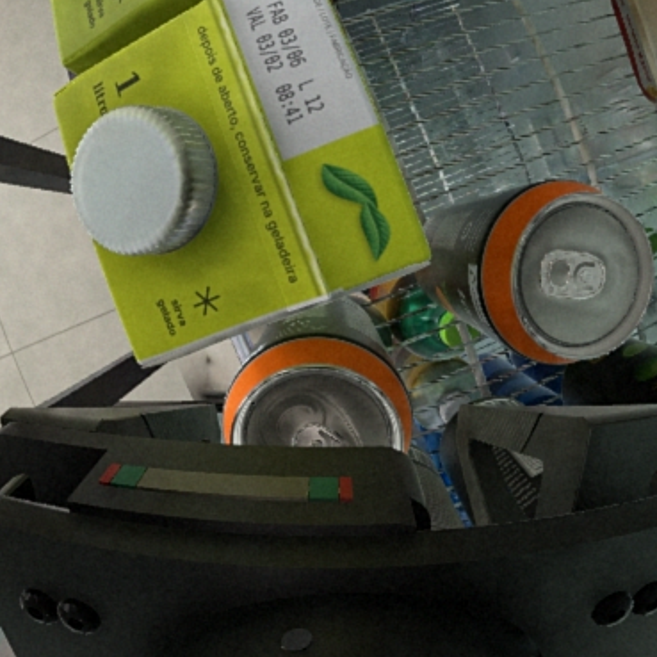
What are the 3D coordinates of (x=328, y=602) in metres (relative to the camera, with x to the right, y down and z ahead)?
(0.000, 0.030, 0.051)

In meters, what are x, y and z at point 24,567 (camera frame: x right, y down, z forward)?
(-0.039, 0.032, 0.053)

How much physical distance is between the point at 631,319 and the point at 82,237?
5.044 feet

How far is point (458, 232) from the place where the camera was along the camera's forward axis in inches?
7.79

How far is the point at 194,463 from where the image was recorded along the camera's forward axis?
0.228 feet

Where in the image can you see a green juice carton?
[273,82]

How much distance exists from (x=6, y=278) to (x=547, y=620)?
1.754 m

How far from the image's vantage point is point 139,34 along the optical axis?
0.105 m

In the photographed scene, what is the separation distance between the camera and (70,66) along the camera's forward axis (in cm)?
10.6

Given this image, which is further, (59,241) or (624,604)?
(59,241)

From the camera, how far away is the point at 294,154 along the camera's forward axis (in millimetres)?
97

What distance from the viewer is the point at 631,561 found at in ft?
0.173

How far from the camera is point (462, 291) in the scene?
188 millimetres

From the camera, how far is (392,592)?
0.173 feet

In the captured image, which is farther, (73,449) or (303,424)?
(303,424)

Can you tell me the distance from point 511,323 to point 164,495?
127 mm

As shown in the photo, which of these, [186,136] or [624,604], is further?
[186,136]
